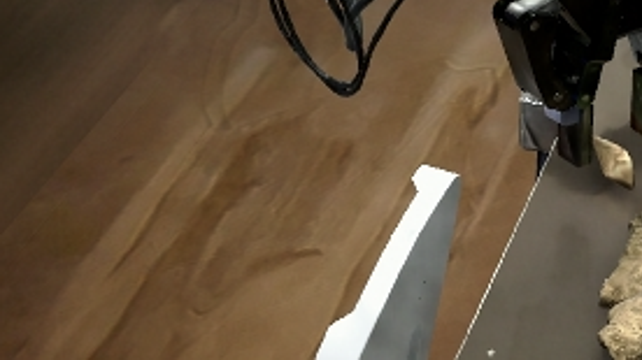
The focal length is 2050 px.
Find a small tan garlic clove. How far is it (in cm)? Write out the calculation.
Location: (619, 156)
Edges: (609, 141), (624, 188)
Span in the image = √((624 − 609)² + (188 − 141)²) = 49 px
True span ≈ 2.6 cm
Depth = focal length × true span ÷ span in the image = 2050 × 2.6 ÷ 49 = 108.8 cm
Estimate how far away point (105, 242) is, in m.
2.677
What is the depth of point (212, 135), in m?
2.921
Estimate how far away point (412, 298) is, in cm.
123.9
